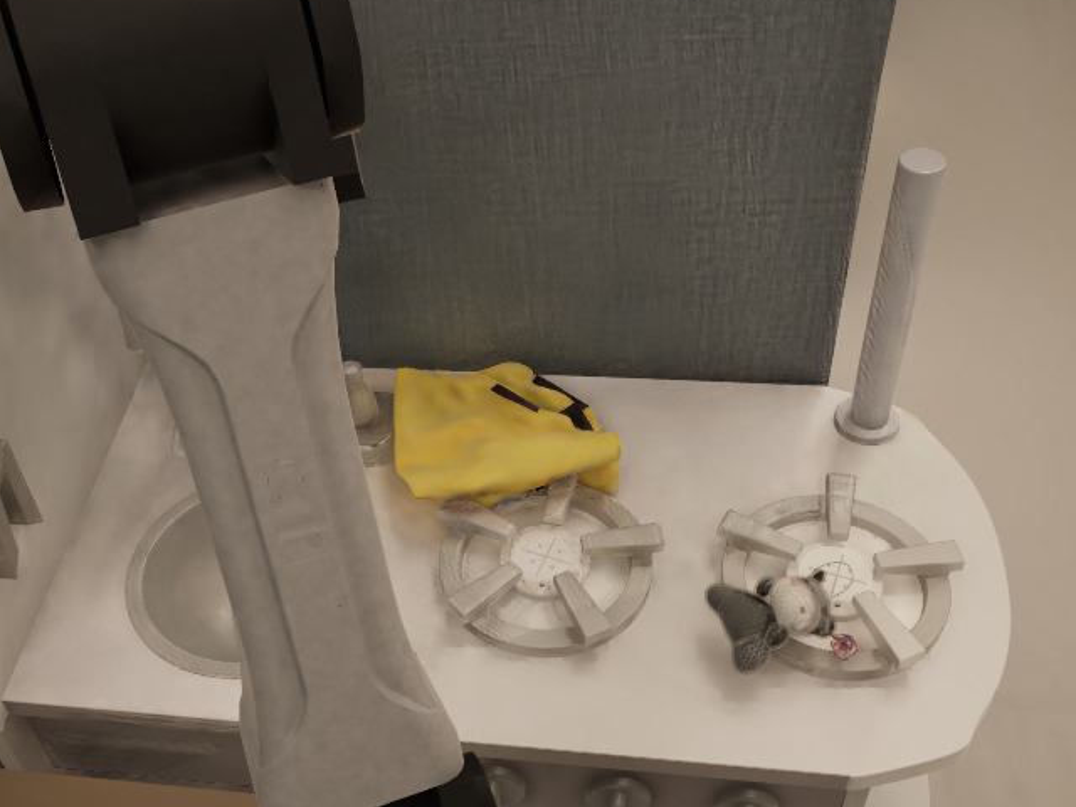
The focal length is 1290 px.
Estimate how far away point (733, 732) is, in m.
0.703
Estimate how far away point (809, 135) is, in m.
0.746
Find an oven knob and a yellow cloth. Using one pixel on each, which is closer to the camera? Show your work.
Oven knob: pixel (621, 789), depth ≈ 72.6 cm
Yellow cloth: pixel (501, 448), depth ≈ 80.6 cm
Comparison: 72.6 < 80.6
Answer: oven knob
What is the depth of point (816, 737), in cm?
69.7
